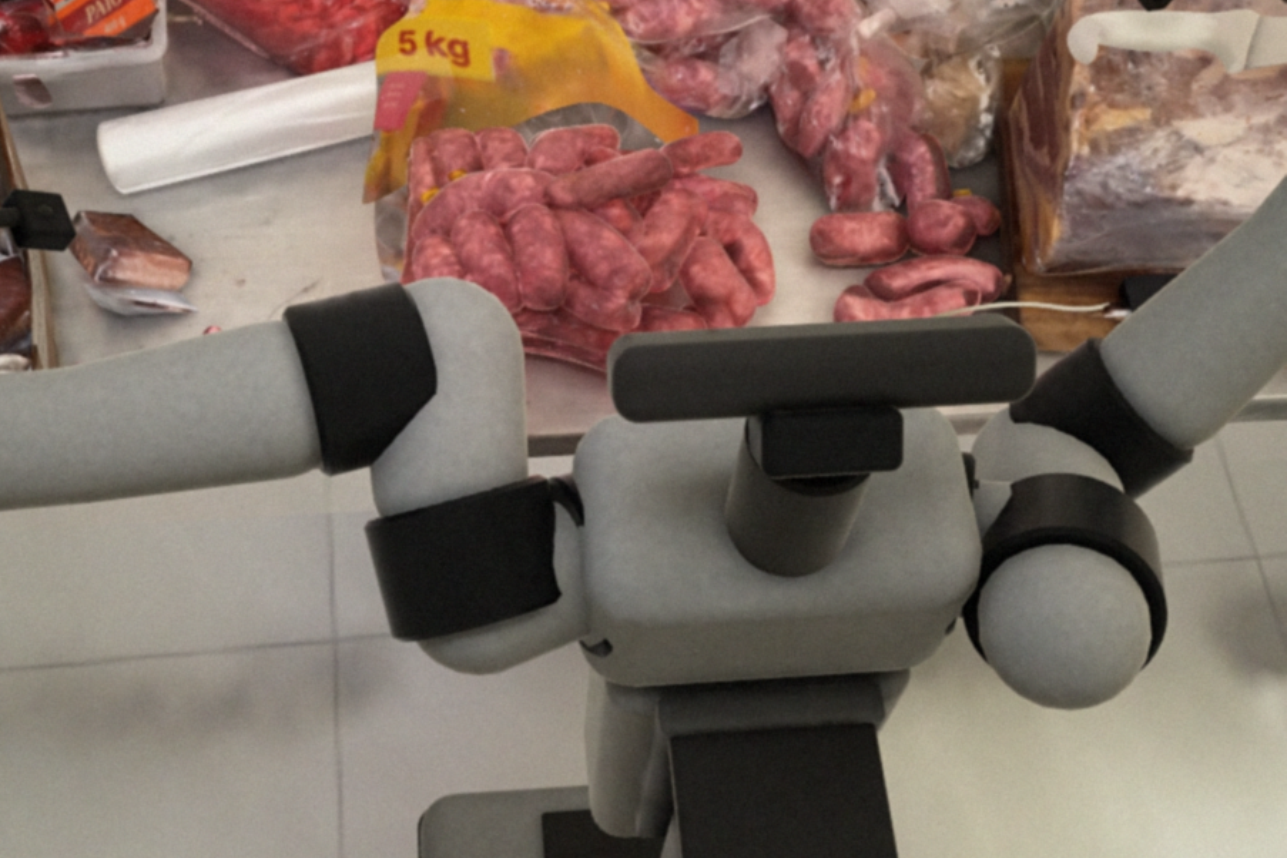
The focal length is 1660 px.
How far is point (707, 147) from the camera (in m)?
1.423
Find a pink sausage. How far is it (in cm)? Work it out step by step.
Location: (632, 181)
Endpoints: (550, 200), (671, 163)
Apparent size = sqrt((671 - 550)^2 + (200 - 163)^2) = 127 px
True size: about 10.8 cm
Depth = focal length * true size / apparent size = 1660 * 10.8 / 127 = 141.2 cm
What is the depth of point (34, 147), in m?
1.533
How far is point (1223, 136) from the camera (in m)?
1.312
